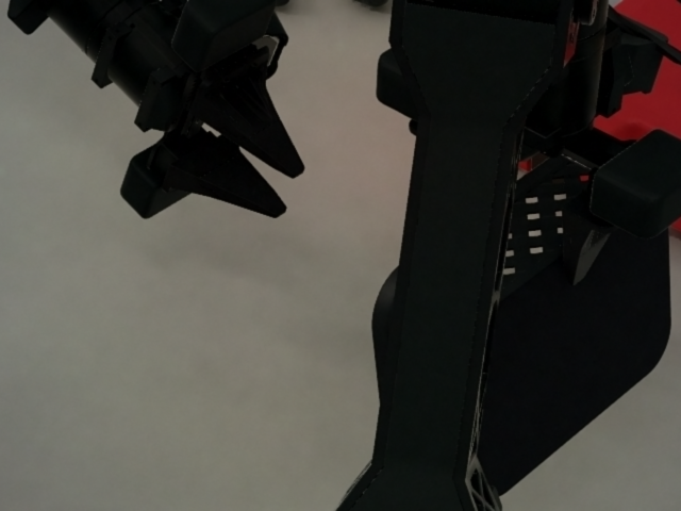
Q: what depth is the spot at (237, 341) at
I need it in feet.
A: roughly 5.3 feet
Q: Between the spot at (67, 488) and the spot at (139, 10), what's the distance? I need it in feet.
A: roughly 1.0 feet
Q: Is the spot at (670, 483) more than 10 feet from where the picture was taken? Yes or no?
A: no
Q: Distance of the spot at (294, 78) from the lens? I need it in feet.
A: roughly 6.1 feet
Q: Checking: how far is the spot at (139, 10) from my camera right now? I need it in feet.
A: roughly 4.9 feet
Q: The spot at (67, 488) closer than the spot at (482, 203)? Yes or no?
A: no
